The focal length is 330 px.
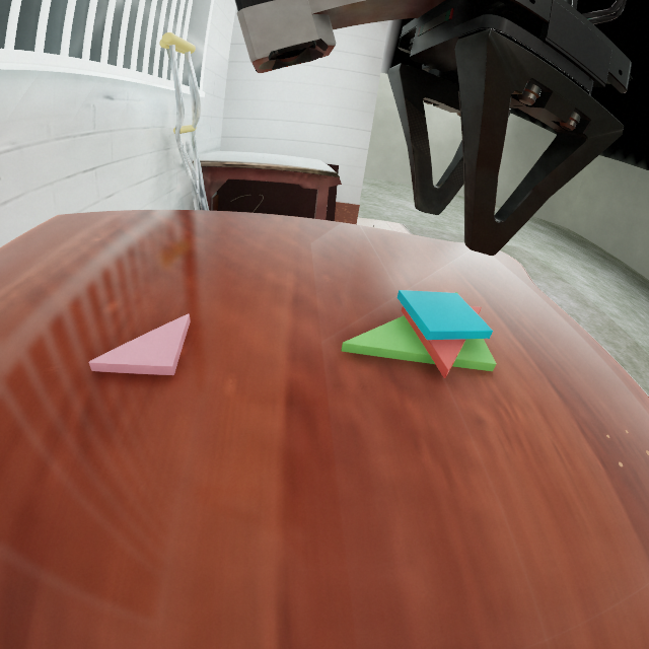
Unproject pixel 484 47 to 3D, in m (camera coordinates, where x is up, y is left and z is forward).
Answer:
(0.077, -0.044, 0.060)

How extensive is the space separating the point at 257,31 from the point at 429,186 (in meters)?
0.111

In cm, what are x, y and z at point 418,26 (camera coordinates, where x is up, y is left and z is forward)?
(13.1, -4.1, 9.8)

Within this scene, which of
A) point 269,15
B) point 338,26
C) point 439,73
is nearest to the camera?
point 269,15

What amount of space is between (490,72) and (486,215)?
5.2 cm

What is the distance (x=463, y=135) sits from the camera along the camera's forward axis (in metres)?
0.092

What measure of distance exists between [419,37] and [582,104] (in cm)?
7.4

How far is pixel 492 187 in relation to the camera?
0.097 metres

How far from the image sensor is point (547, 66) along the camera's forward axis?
60 mm

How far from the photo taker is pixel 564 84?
0.208 feet

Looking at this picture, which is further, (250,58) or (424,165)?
(424,165)

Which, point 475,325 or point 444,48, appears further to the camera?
point 475,325

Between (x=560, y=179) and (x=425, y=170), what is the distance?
7.2cm

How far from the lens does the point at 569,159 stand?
0.278 feet

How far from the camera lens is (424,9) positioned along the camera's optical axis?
0.089 metres

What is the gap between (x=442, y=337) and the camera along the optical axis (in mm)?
142

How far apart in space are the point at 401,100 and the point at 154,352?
162 millimetres

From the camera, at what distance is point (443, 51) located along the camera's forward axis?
8.9cm

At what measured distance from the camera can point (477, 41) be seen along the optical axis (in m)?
0.062

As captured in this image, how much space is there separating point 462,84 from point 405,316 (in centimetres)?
11.3

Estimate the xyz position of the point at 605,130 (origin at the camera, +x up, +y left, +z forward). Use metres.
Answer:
(0.070, -0.101, 0.072)

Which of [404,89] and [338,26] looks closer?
[338,26]

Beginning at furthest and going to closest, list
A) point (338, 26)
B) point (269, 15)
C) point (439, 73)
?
1. point (439, 73)
2. point (338, 26)
3. point (269, 15)
